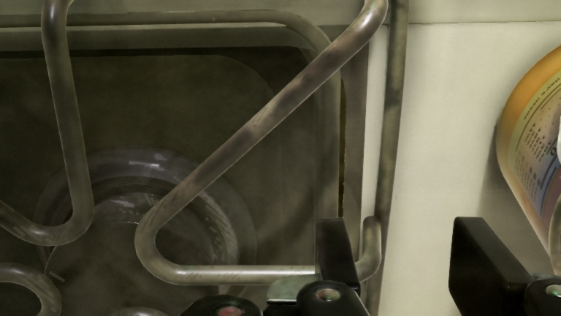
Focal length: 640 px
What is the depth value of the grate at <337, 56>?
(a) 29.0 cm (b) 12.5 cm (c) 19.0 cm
c
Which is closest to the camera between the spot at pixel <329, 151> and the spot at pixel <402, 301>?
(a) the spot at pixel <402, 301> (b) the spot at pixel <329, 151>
b
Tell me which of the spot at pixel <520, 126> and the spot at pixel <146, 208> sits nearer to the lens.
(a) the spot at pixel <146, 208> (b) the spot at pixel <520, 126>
b
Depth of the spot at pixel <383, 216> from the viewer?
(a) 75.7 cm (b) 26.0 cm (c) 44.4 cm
b
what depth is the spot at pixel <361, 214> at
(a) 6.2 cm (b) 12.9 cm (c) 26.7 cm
c
